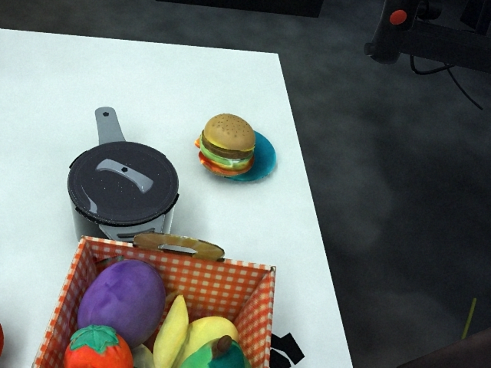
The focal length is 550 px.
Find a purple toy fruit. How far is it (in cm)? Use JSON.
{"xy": [139, 286], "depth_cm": 46.2}
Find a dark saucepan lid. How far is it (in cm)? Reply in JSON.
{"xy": [146, 182], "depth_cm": 55.0}
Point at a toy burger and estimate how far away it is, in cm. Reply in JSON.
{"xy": [228, 146], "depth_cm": 66.2}
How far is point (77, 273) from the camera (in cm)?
47.4
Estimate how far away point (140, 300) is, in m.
0.458
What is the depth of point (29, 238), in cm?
59.5
